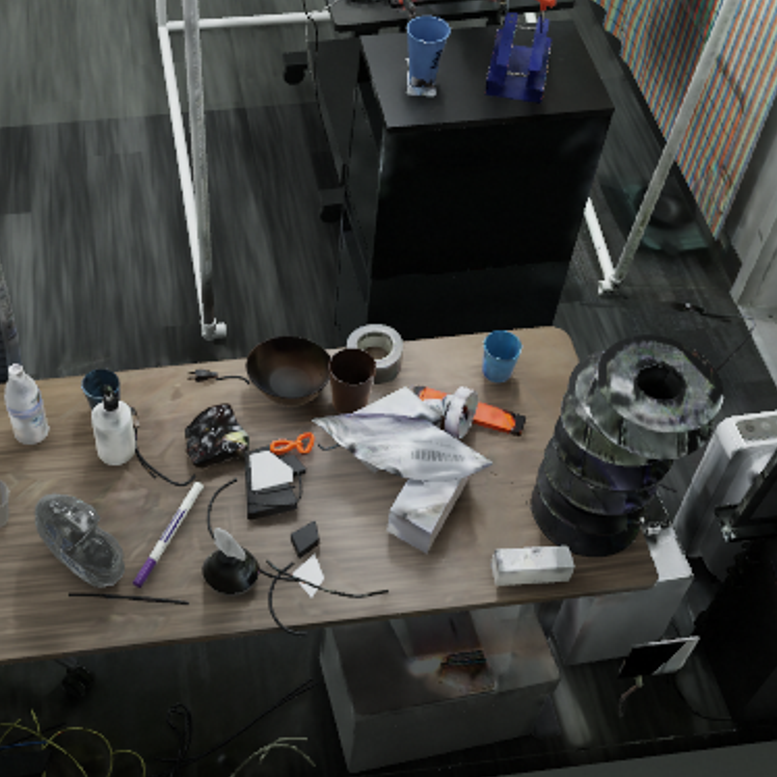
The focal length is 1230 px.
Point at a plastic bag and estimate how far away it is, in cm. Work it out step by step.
Position in the image: (414, 451)
Endpoints: (320, 417), (479, 470)
Apparent size = sqrt((479 - 320)**2 + (470 - 417)**2) = 168 px
Physical size ~ 31.1 cm
Distance = focal length * physical size / apparent size = 1230 * 31.1 / 168 = 227.7 cm
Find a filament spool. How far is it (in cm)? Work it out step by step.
Position in the image: (682, 424)
Endpoints: (596, 377), (714, 417)
Apparent size = sqrt((714 - 596)**2 + (417 - 377)**2) = 125 px
Physical size ~ 18.9 cm
Distance = focal length * physical size / apparent size = 1230 * 18.9 / 125 = 186.0 cm
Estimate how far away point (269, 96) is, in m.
4.18
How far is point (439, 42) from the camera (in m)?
2.58
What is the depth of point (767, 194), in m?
3.37
